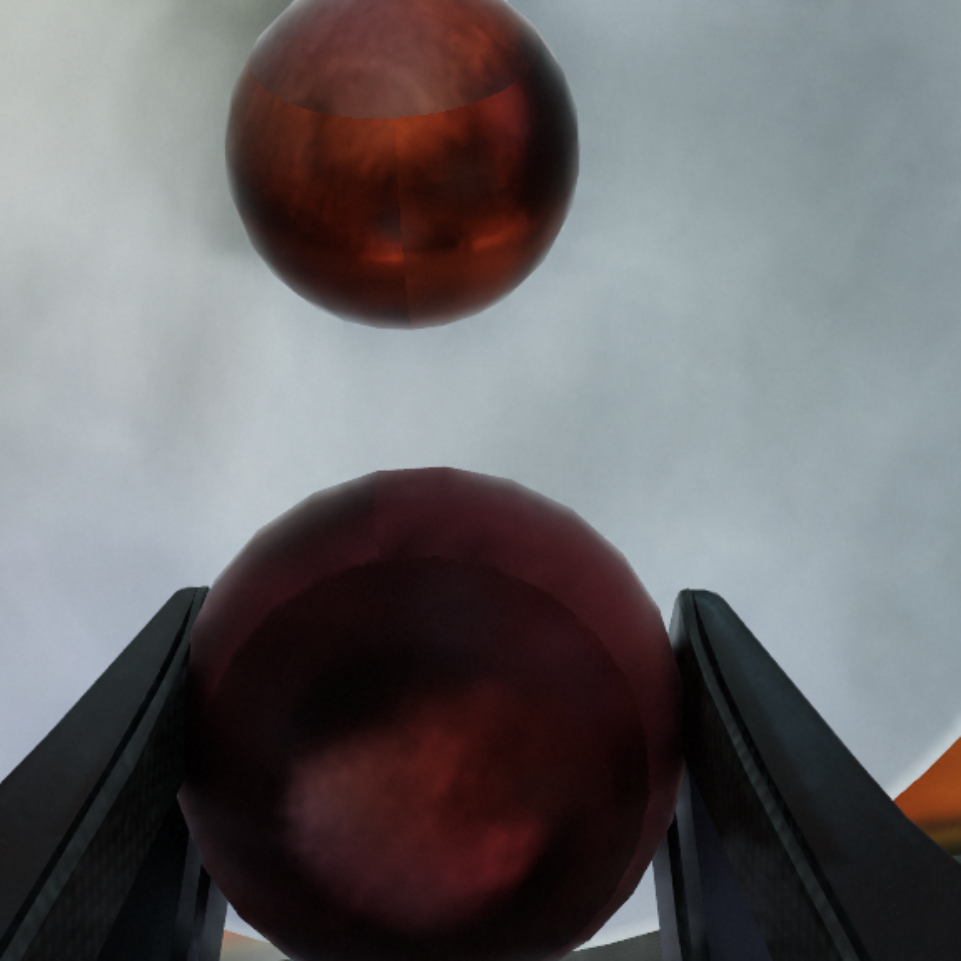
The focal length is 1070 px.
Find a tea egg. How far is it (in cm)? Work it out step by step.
Position in the image: (357, 673)
Endpoints: (183, 714), (681, 714)
Apparent size = 681 - 183 = 498 px
Real size ~ 4.1 cm
Depth = focal length * real size / apparent size = 1070 * 4.1 / 498 = 8.8 cm
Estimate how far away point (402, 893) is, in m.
0.080
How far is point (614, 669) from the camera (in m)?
0.085
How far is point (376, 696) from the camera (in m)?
0.079
